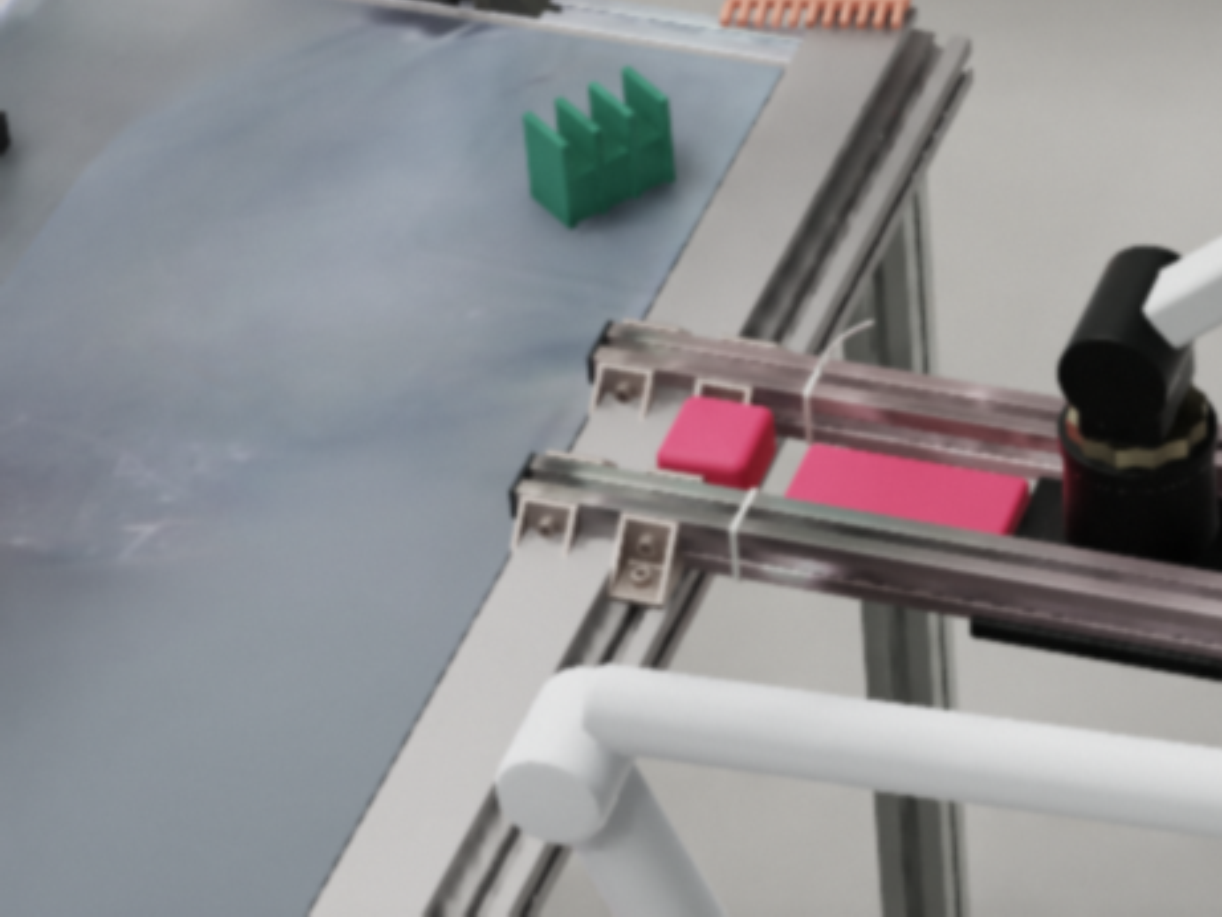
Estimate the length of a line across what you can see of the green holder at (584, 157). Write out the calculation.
Actual size: about 7.7 cm
Opposite edges: (530, 179), (670, 114)
Size in pixels = sqrt((670 - 530)^2 + (179 - 114)^2) = 154 px
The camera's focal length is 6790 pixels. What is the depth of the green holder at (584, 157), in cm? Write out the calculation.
Distance from the camera = focal length * actual size / size in pixels = 6790 * 7.7 / 154 = 339.5 cm
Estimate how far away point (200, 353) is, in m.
3.29
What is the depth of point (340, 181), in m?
3.40
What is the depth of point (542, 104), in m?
3.44
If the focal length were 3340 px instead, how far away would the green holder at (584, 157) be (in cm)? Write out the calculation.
Distance from the camera = focal length * actual size / size in pixels = 3340 * 7.7 / 154 = 167.0 cm
